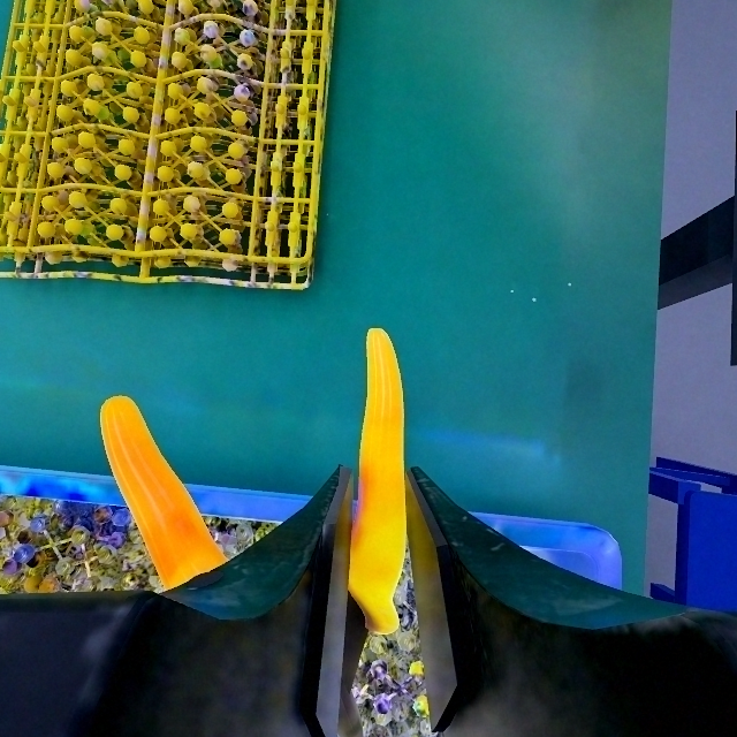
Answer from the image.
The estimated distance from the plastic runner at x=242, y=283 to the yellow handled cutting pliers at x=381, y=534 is 6 in.
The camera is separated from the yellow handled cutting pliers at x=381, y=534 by 4 in.
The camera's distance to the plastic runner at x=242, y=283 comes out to 8 in.
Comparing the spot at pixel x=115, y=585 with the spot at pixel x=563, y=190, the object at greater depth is the spot at pixel x=563, y=190.
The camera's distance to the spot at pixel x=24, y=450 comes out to 9 in.
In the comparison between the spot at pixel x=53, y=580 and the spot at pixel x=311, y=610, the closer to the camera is the spot at pixel x=311, y=610.
